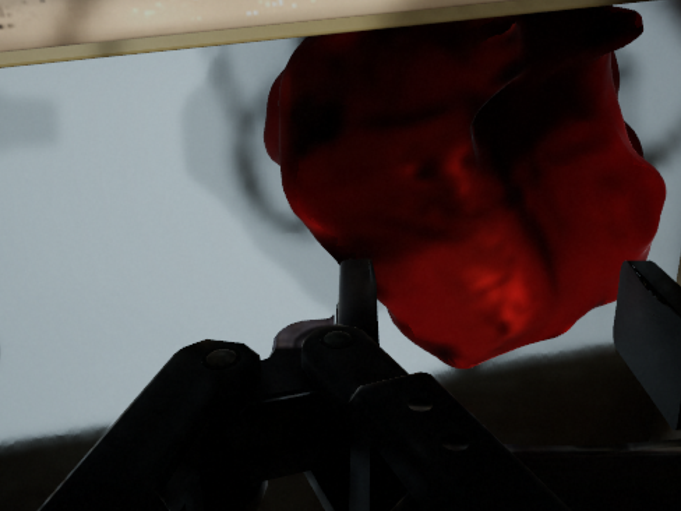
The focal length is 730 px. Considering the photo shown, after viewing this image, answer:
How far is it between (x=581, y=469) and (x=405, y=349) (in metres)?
0.373

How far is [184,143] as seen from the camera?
1.237 feet

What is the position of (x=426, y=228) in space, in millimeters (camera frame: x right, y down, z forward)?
(38, -12, 323)

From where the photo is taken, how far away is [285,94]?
12.60 inches

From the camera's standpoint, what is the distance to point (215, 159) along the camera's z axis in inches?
15.11

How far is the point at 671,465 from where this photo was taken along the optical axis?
3.64 inches

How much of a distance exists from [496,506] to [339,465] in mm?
53

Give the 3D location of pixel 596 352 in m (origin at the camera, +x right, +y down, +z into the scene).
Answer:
(0.175, 0.066, 0.492)

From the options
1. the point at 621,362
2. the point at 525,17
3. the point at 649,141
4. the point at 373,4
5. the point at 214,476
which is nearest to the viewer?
the point at 214,476

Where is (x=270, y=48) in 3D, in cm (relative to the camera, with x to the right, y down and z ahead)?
(-3.5, -10.3, 36.0)

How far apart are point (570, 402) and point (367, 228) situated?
26.5 centimetres

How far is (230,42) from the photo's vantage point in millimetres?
218

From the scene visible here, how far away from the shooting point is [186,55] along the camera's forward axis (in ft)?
1.167

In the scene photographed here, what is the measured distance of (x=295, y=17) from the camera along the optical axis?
0.591 feet

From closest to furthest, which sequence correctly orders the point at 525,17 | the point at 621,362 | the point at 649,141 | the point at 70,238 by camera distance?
the point at 525,17 < the point at 70,238 < the point at 649,141 < the point at 621,362

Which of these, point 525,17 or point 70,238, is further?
point 70,238

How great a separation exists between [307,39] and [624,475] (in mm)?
270

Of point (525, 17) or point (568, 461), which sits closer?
point (568, 461)

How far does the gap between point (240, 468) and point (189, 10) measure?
0.111m

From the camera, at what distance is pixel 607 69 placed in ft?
1.065

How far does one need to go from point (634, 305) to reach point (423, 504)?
0.091 m

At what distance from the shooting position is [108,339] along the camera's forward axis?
427mm
